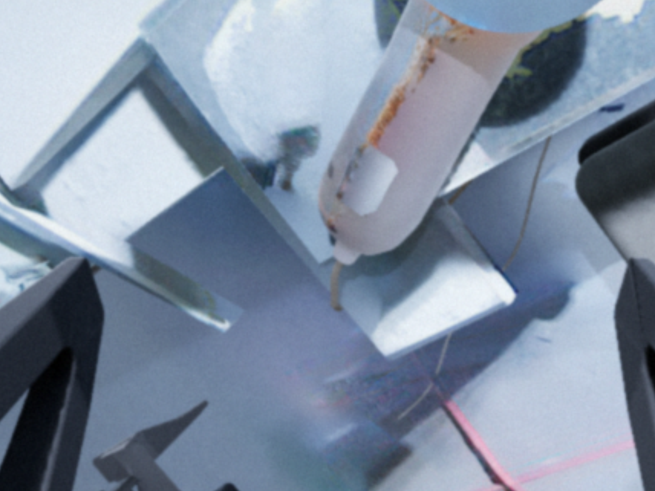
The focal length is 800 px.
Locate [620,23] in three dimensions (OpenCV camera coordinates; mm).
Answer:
(147, -112, 396)

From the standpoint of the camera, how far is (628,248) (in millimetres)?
1089

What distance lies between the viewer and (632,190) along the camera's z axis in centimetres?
104.1

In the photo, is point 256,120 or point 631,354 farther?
point 256,120

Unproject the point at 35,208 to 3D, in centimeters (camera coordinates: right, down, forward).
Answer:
(-27.2, -3.4, 76.6)

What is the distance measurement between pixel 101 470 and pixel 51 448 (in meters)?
0.453

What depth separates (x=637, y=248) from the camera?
108.0 cm

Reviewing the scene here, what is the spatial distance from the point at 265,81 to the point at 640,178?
66.9 cm

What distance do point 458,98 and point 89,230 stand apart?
46.4cm

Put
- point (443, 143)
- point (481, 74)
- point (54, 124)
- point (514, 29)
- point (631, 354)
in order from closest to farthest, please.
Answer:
point (631, 354) < point (514, 29) < point (481, 74) < point (443, 143) < point (54, 124)

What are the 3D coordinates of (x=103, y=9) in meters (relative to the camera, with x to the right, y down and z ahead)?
(-0.158, -0.166, 0.574)

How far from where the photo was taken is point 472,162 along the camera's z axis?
482 millimetres

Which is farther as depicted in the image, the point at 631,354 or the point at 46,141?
the point at 46,141

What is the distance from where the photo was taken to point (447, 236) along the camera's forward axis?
0.540 meters

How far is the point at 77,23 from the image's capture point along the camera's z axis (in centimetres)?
59.4

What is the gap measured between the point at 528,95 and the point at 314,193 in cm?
17.6

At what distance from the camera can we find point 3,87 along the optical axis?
0.676m

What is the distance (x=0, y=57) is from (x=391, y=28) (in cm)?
35.7

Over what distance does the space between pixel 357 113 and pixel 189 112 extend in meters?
0.210

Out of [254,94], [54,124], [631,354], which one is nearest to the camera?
[631,354]

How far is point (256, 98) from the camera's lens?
54.3cm

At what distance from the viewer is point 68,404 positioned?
12.6 cm

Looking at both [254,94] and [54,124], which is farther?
[54,124]
